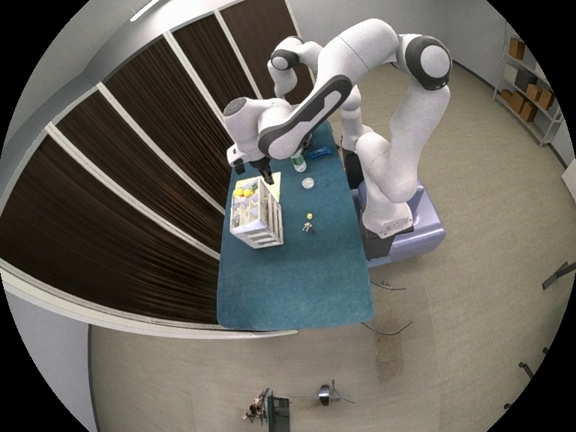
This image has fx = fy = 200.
Compare the depth of the white drawer organizer seen at (263, 235) and the surface at (230, 121). Which is farther?
the white drawer organizer seen at (263, 235)
Of the surface at (193, 175) and the surface at (227, 314), which is a longer way from the camera?
the surface at (193, 175)
Give me the depth of the surface at (203, 67).
1.031 meters
At what distance from the camera does the surface at (170, 61) appear?
0.836 meters
Tell me how far into the scene the surface at (189, 184) sits, measured from the camera.
1.379 meters
Need depth of the surface at (178, 186) from the camera.
1.216 meters
